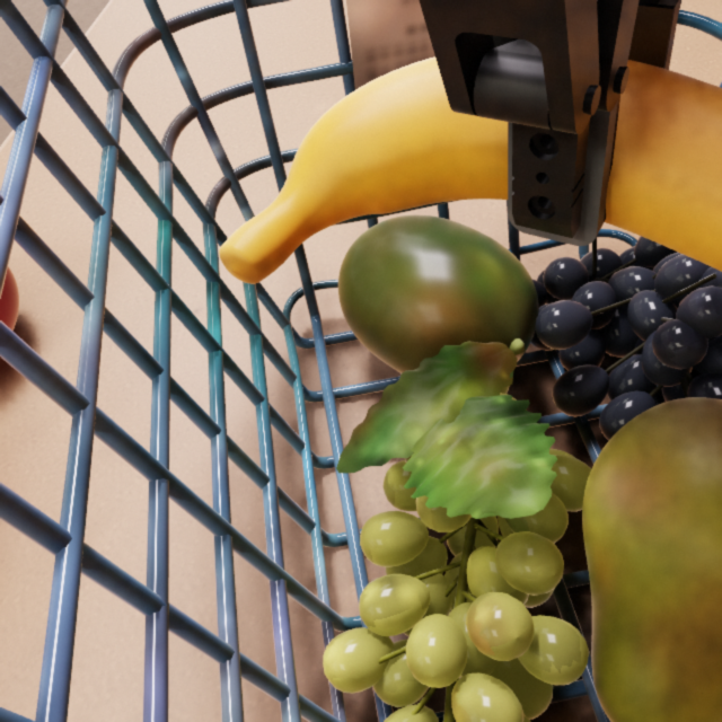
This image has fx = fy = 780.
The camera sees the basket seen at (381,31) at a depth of 26.5cm.
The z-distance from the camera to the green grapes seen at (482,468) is 20.1cm.
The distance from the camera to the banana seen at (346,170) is 19.2cm.
